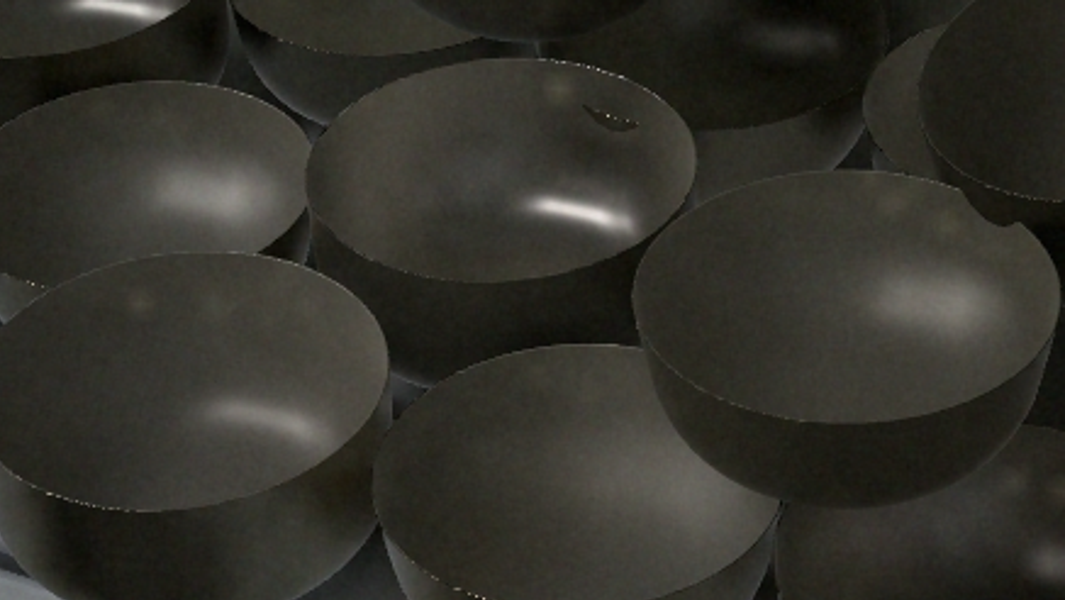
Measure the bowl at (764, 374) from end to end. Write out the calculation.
Real span ~ 12.1 cm
Edges: (640, 340), (1052, 340)
Apparent span = 1052 - 640 = 412 px
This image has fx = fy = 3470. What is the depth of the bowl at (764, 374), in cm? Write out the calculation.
Distance = focal length * real span / apparent span = 3470 * 12.1 / 412 = 101.9 cm
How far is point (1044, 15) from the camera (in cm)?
111.5
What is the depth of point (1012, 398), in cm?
98.4
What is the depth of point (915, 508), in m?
1.048
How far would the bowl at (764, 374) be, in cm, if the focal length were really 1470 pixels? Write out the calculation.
Distance = focal length * real span / apparent span = 1470 * 12.1 / 412 = 43.2 cm
